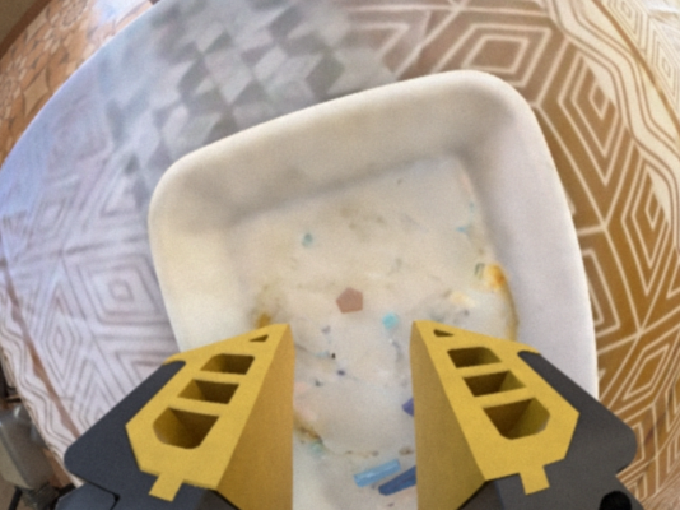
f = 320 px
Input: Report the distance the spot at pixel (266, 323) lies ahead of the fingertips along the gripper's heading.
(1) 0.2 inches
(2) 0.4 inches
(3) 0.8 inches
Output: (3)
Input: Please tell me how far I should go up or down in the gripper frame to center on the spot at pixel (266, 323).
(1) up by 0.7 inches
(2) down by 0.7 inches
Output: (2)
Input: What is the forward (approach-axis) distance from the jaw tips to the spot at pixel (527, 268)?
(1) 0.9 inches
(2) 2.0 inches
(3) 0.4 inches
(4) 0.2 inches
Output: (1)
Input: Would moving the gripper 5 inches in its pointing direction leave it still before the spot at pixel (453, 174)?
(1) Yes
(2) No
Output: (2)
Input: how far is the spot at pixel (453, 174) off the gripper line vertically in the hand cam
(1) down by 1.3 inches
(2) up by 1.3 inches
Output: (2)
